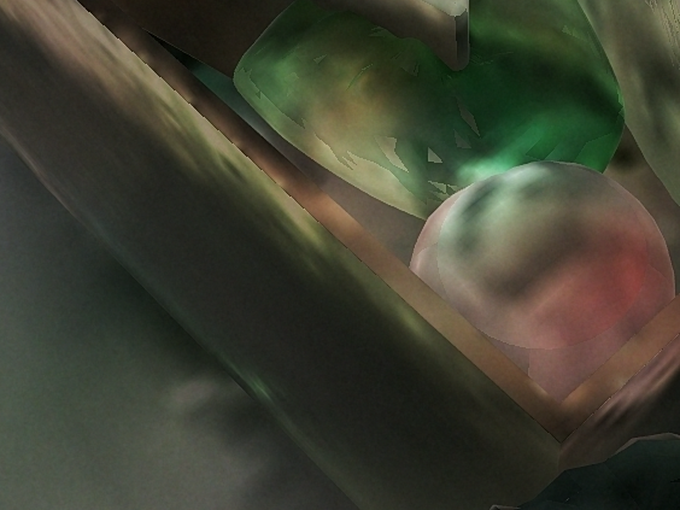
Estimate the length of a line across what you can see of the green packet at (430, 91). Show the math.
Real size ≈ 6.5 cm
Opposite edges: (282, 137), (599, 40)
Size in pixels = √((599 − 282)² + (137 − 40)²) = 332 px
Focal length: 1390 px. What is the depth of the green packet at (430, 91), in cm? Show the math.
Depth = focal length × real size ÷ size in pixels = 1390 × 6.5 ÷ 332 = 27.2 cm
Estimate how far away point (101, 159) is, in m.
0.401
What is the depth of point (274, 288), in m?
0.329
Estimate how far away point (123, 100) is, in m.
0.314
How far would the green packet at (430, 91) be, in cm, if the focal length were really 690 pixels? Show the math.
Depth = focal length × real size ÷ size in pixels = 690 × 6.5 ÷ 332 = 13.5 cm
